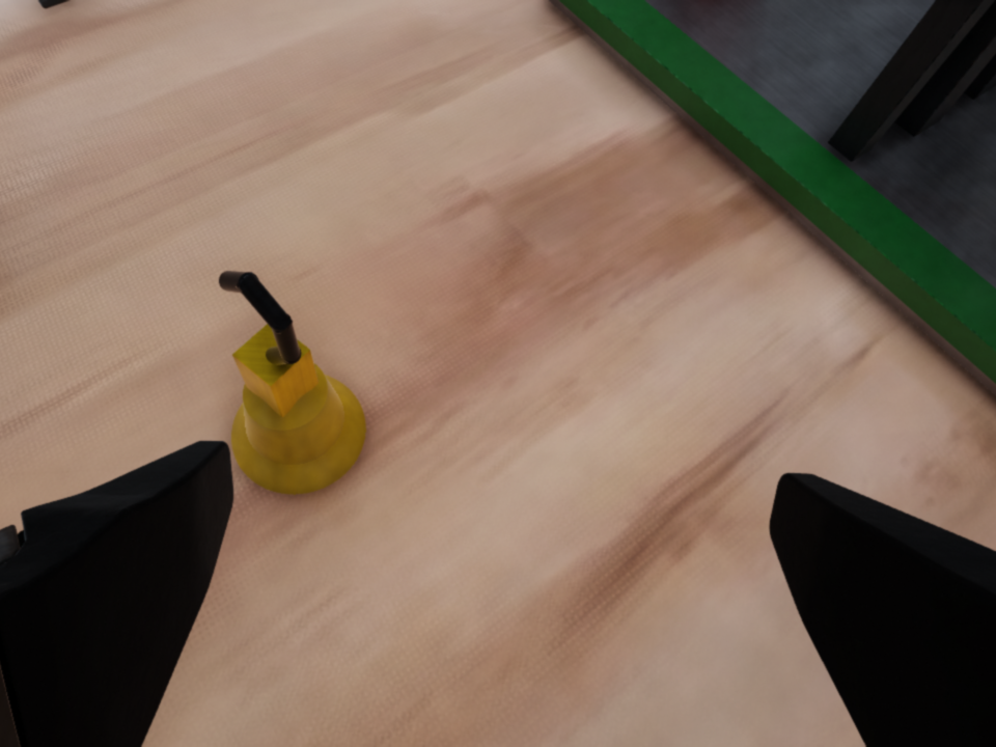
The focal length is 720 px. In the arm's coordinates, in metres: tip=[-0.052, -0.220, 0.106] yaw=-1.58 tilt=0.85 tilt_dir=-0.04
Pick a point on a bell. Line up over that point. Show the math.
Bell: pixel (320, 442)
Spot straight below the gripper: (474, 598)
Error right in the image: about -0.039 m
Error up in the image: about 0.034 m
Image right, in the arm's axes = (cos(yaw), sin(yaw)) = (cos(-1.58), sin(-1.58)) = (-0.009, -1.000)
Image up, in the arm's axes = (-sin(yaw), cos(yaw)) = (1.000, -0.009)
Move = error right * image right + error up * image up = -0.039 * (-0.009, -1.000) + 0.034 * (1.000, -0.009) = (0.034, 0.039) m
Target = tip + move = (-0.052, -0.220) + (0.034, 0.039) = (-0.018, -0.181) m
Length of the move = sqrt(0.034^2 + 0.039^2) = 0.052 m
Lined up before moving (within 0.02 m)? 0.052 >= 0.02, so no
